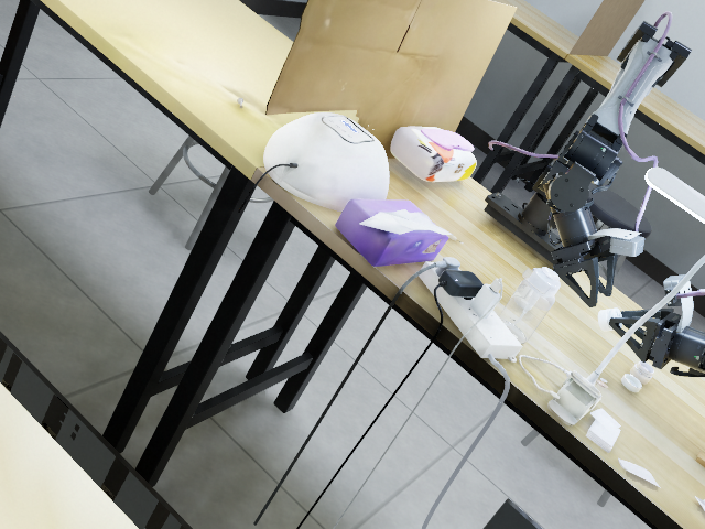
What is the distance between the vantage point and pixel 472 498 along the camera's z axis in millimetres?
2259

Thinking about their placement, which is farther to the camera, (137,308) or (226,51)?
(137,308)

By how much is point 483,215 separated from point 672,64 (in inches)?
17.70

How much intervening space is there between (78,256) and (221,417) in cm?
59.4

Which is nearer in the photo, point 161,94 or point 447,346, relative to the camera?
point 447,346

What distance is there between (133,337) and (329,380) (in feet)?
1.759

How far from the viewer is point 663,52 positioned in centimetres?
141.8

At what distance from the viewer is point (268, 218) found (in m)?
1.484

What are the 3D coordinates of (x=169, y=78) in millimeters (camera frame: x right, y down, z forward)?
(-315, -319, 1541)

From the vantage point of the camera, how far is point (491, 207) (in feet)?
5.571

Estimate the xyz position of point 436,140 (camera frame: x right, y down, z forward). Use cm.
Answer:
(16.0, -23.6, 169.4)

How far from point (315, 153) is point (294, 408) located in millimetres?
972

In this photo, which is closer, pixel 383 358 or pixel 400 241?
pixel 400 241

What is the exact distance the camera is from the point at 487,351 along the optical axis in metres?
1.261

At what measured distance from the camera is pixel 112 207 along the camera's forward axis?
2.555 metres

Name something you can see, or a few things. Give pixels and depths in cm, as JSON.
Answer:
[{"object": "purple tissue pack", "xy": [378, 236], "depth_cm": 132.3}, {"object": "white nail lamp", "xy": [356, 158], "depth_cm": 142.9}, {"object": "wet wipes pack", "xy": [451, 150], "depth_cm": 170.4}, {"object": "white power strip", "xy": [484, 337], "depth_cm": 126.4}]

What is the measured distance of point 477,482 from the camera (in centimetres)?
232.6

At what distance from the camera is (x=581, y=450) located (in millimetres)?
1217
